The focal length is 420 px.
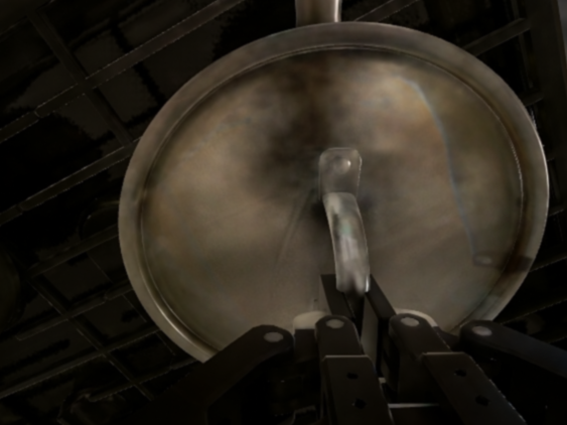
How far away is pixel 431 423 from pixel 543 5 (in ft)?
0.95

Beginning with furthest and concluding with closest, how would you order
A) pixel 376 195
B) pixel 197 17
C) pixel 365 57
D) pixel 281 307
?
pixel 197 17, pixel 281 307, pixel 376 195, pixel 365 57

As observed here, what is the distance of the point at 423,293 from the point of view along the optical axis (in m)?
0.21

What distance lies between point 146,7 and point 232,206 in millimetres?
221

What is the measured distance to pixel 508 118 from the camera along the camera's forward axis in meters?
0.17

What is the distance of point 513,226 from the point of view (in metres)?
0.20

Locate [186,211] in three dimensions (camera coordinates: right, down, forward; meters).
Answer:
(-0.043, 0.000, 0.186)

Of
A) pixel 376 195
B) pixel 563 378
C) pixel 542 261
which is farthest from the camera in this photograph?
pixel 542 261

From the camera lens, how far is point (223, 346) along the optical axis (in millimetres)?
228

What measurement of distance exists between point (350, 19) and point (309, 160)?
0.683ft

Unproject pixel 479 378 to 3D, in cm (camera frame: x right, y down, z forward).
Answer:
(4.2, 3.6, 9.1)

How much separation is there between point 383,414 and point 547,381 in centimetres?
5.0

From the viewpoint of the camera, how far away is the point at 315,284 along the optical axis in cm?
20.4

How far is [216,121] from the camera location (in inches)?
6.60

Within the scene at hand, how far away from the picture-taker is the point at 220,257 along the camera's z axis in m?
0.20

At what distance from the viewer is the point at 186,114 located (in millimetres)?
168

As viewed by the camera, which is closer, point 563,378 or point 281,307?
point 563,378

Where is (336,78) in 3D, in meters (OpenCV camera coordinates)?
(0.020, -0.051, 0.162)

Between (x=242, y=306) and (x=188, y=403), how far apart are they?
12.1 cm

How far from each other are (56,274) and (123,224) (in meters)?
0.31

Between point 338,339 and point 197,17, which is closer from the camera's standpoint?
point 338,339

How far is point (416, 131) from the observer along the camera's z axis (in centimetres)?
17.2

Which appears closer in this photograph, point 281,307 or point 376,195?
point 376,195
